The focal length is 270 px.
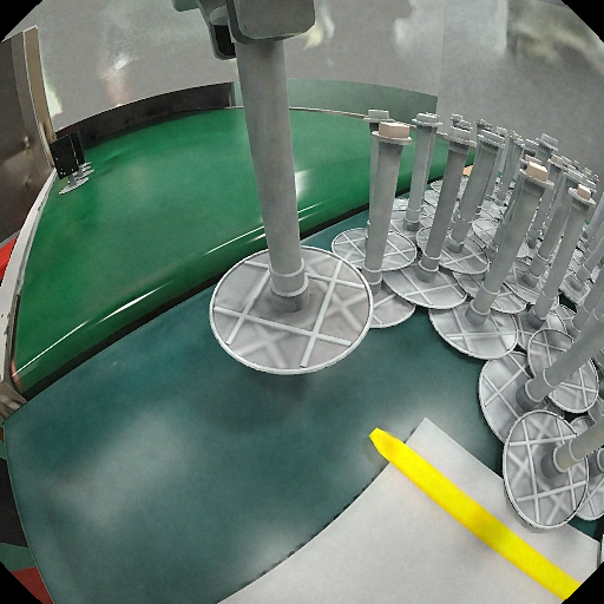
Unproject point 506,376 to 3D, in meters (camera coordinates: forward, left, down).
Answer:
(0.176, -0.168, 0.062)

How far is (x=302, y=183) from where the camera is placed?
0.395 meters

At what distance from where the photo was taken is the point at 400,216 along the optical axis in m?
0.351

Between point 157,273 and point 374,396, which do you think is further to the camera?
point 157,273

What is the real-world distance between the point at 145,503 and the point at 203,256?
22.5 cm

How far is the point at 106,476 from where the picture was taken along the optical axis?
0.127 metres

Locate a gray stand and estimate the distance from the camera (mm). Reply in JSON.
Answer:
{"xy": [321, 304], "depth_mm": 156}

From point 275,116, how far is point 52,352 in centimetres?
27.0

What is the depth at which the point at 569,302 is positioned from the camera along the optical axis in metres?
0.239

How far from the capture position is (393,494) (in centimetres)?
12.2

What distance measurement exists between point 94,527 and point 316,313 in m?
0.209

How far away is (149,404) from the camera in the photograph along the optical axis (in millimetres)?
170

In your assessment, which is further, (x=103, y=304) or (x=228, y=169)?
(x=228, y=169)

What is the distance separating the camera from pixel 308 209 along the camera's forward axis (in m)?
0.334

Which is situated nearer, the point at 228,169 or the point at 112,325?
the point at 112,325

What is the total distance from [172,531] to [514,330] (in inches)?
12.30

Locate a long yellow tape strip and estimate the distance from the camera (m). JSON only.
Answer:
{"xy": [415, 471], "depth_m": 0.130}

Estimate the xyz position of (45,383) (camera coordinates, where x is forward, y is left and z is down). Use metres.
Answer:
(0.171, 0.244, 0.078)

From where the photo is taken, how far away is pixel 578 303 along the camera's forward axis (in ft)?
0.723
